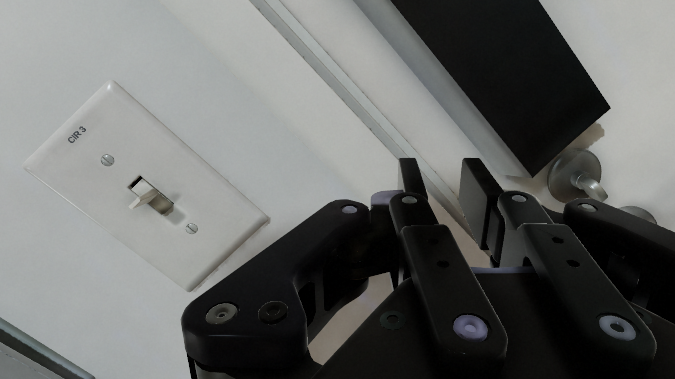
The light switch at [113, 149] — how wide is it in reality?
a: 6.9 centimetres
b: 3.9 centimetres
a
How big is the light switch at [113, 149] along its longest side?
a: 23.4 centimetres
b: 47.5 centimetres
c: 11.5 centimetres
c
